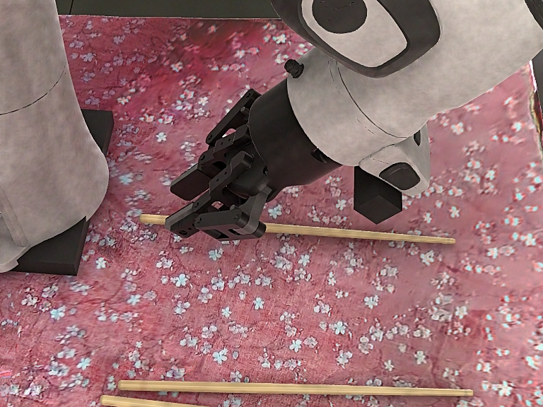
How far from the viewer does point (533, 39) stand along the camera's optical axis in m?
0.612

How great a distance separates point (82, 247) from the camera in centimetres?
84.3

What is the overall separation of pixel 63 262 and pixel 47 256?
0.015m

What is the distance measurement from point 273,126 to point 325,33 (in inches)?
4.76

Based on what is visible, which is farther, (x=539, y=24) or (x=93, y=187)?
(x=93, y=187)

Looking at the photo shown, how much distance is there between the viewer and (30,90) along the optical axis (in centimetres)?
73.2

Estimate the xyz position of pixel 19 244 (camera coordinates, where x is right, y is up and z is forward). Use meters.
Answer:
(-0.203, -0.033, 0.819)

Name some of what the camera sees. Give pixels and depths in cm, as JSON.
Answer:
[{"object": "wooden chopstick", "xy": [275, 386], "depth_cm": 76.3}]

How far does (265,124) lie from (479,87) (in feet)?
0.511

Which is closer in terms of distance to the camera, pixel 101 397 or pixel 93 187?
pixel 101 397

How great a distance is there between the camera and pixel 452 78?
2.073 feet

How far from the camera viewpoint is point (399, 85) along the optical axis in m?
0.647

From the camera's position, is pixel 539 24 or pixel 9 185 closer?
pixel 539 24

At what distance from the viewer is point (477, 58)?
0.619 meters

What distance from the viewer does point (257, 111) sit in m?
0.727

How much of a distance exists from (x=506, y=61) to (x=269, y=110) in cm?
17.4

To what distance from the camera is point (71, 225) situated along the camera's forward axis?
2.754 feet

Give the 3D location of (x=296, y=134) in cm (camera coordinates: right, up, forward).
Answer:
(1.7, 4.8, 70.2)
